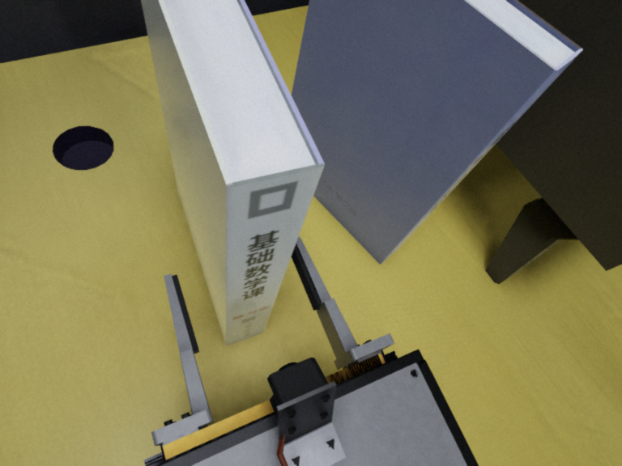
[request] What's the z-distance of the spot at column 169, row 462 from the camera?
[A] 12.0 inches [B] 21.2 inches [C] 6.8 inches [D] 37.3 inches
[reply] [C] 6.8 inches
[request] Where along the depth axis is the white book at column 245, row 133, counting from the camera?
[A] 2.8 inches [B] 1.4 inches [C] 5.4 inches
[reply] [C] 5.4 inches
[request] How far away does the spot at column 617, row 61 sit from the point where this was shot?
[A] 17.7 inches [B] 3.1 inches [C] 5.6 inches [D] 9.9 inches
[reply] [D] 9.9 inches
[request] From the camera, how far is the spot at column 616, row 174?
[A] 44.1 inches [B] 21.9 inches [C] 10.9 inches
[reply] [C] 10.9 inches
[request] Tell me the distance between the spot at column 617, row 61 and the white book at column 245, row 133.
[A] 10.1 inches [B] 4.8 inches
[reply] [A] 10.1 inches
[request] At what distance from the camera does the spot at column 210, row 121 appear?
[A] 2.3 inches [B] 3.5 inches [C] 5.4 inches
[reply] [C] 5.4 inches
